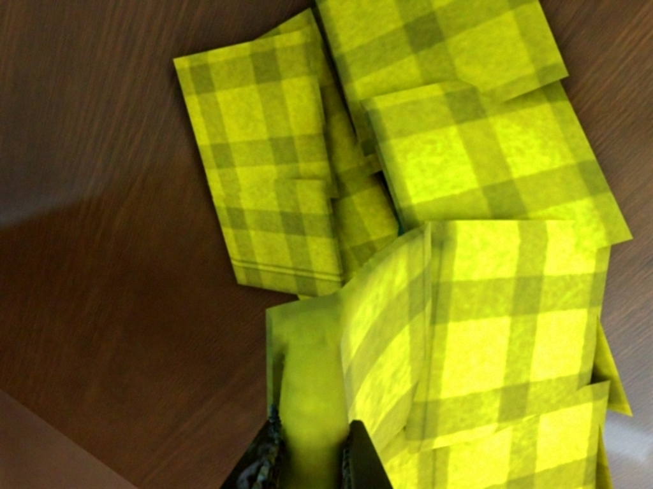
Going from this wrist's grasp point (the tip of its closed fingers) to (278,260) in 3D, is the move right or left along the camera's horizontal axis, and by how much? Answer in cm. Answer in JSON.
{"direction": "left", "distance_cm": 2.5}

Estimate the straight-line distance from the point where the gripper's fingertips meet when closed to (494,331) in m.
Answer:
0.090

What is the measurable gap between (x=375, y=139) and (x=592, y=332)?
112 millimetres

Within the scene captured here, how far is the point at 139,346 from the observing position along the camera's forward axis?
0.362 metres

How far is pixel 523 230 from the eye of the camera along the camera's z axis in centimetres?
15.8

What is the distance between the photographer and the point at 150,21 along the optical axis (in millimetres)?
254

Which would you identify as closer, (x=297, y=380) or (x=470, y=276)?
(x=297, y=380)

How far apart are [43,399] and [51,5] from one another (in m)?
0.342

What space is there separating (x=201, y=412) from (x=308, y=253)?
0.194 meters

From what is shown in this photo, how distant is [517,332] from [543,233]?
3.6 cm

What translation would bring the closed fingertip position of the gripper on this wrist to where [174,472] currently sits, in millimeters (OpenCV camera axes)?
(-132, 163, 322)

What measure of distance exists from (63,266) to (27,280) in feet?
0.148

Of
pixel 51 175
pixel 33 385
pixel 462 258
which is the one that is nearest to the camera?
pixel 462 258

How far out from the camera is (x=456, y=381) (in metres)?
0.156

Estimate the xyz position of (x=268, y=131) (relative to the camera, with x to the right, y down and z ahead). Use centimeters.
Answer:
(-2.9, -5.7, 23.5)

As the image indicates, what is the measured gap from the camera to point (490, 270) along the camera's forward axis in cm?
15.4

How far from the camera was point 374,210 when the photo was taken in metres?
0.236

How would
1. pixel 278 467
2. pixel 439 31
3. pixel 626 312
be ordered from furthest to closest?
1. pixel 626 312
2. pixel 439 31
3. pixel 278 467

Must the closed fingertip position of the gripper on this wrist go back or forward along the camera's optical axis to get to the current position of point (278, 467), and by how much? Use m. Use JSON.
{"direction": "back", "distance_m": 0.021}

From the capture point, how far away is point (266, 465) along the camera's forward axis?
66 millimetres

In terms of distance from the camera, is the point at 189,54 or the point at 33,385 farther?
the point at 33,385

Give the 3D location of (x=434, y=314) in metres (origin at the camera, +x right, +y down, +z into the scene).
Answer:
(0.034, 0.022, 0.147)

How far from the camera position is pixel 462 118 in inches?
6.99

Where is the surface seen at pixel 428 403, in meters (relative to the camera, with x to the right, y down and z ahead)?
(0.033, 0.052, 0.153)

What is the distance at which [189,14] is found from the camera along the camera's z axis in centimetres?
24.6

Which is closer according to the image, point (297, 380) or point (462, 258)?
point (297, 380)

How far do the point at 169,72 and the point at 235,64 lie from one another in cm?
5.8
